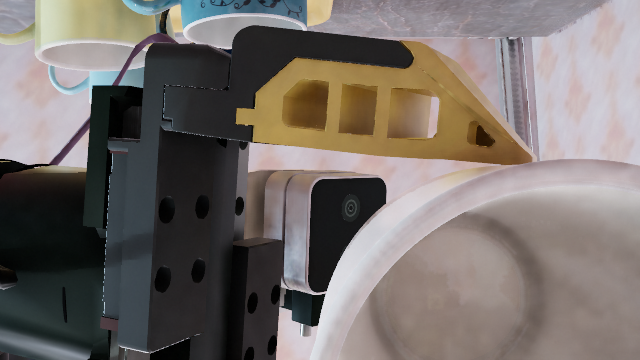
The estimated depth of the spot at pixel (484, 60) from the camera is 100.5cm.
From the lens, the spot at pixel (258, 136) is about 15.1cm away.
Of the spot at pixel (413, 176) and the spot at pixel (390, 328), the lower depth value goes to the spot at pixel (390, 328).
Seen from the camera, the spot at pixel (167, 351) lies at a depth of 18.9cm.
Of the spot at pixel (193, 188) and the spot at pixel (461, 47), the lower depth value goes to the spot at pixel (193, 188).
